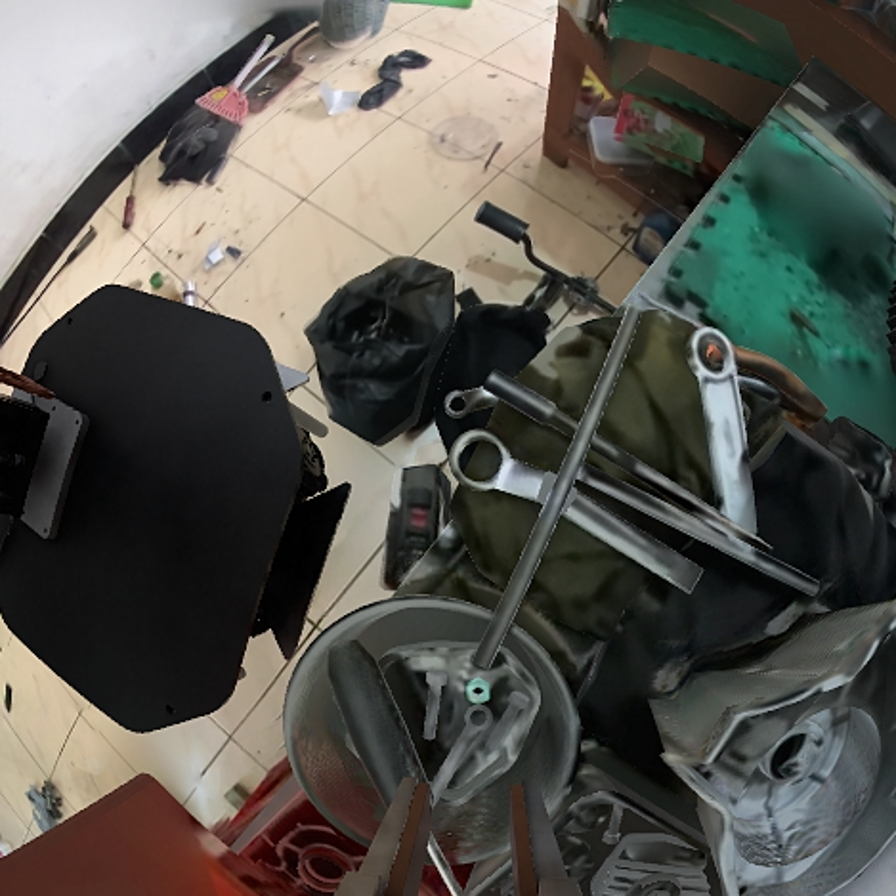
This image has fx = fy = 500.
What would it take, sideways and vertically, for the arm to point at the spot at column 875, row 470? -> Needs 25.7 cm to the right and 10.0 cm up to point at the spot at column 875, row 470.
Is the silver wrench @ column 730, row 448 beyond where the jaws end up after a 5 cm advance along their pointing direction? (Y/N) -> Y.
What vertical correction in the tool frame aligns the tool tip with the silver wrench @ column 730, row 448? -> In gripper coordinates, the vertical correction needed to align with the silver wrench @ column 730, row 448 is 11.1 cm up.
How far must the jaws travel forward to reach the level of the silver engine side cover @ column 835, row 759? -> The silver engine side cover @ column 835, row 759 is 9.8 cm ahead.
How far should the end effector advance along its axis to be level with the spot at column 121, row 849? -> 8.4 cm more.
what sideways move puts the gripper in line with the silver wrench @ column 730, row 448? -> 13.0 cm to the right, roughly.
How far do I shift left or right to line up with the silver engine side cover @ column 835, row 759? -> About 19.7 cm to the right.
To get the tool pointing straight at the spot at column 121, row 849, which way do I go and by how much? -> Move the gripper 21.2 cm to the left and 13.2 cm down.
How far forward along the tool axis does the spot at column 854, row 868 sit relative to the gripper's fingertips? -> The spot at column 854, row 868: 4.3 cm.
